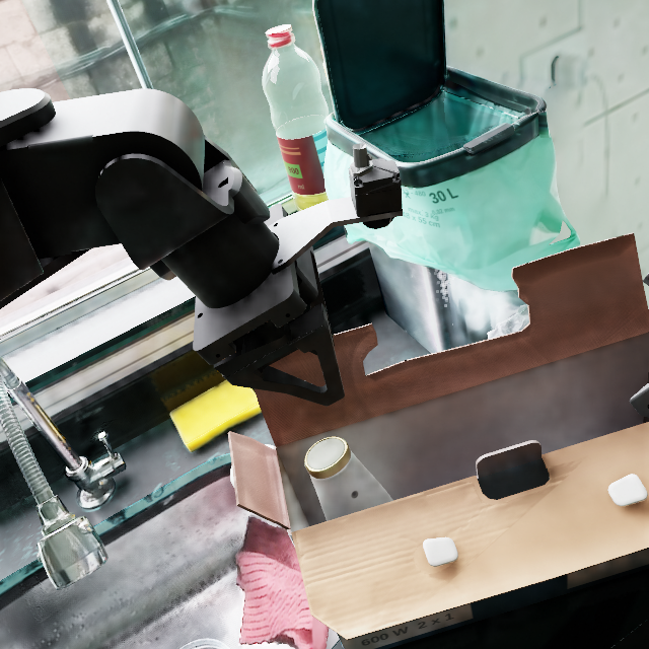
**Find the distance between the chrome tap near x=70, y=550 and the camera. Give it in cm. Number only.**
56.6

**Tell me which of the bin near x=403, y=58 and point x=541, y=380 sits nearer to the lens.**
point x=541, y=380

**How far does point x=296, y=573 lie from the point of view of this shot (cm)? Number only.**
83.5

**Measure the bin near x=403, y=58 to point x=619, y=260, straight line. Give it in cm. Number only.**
39.5

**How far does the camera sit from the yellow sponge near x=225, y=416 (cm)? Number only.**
86.2

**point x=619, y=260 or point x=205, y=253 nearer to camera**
point x=205, y=253

